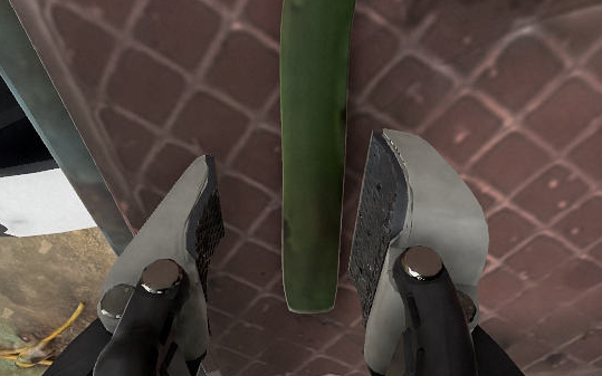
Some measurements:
Report the depth value at the spot at (x=351, y=372). (in inches) Answer: 8.9 inches
I'd like to know which is nearer the camera: the spot at (x=548, y=326) or the spot at (x=493, y=64). Answer: the spot at (x=493, y=64)
Which would the camera see as farther away: the spot at (x=326, y=177) or the spot at (x=144, y=232)? Answer: the spot at (x=326, y=177)
What's the depth of the spot at (x=180, y=358) in this frame (inches)? Answer: 3.3 inches
Measure how far the spot at (x=144, y=232) and the spot at (x=493, y=64) are from each other. (in inches) Answer: 4.3 inches
Depth to the spot at (x=323, y=185), please. (in inches) Answer: 5.9 inches
